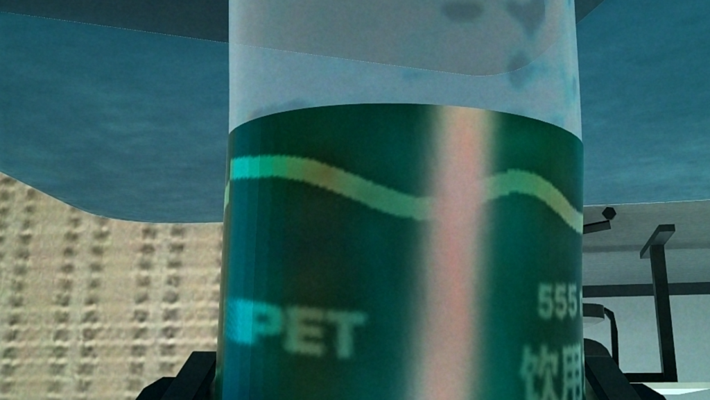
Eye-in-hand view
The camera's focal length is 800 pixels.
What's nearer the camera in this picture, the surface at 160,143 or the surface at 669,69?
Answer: the surface at 669,69
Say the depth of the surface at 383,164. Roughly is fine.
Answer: approximately 11 cm
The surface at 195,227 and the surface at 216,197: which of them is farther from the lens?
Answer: the surface at 195,227
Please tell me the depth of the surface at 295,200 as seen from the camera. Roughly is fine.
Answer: approximately 12 cm
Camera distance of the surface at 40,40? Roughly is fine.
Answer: approximately 29 cm
